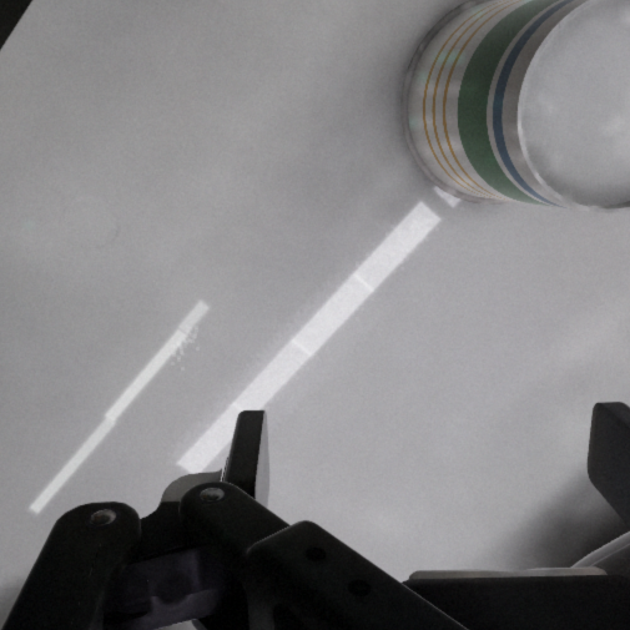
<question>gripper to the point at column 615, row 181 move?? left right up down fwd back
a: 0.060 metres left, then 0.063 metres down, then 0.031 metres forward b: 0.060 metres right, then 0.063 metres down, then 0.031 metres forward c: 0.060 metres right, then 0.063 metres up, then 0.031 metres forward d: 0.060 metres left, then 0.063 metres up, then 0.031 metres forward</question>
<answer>c</answer>
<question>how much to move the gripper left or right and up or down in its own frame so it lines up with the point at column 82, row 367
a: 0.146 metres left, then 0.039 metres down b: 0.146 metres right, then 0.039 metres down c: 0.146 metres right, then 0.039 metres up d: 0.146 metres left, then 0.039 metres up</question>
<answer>a</answer>
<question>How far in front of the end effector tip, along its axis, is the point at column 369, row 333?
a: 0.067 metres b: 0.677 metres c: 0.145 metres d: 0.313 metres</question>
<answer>c</answer>
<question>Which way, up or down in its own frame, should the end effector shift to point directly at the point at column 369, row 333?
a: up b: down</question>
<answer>b</answer>
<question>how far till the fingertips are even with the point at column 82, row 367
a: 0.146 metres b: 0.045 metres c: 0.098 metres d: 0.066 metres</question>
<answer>a</answer>
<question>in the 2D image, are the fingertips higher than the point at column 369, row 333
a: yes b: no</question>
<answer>b</answer>
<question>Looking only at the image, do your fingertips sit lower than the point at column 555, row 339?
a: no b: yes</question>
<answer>b</answer>
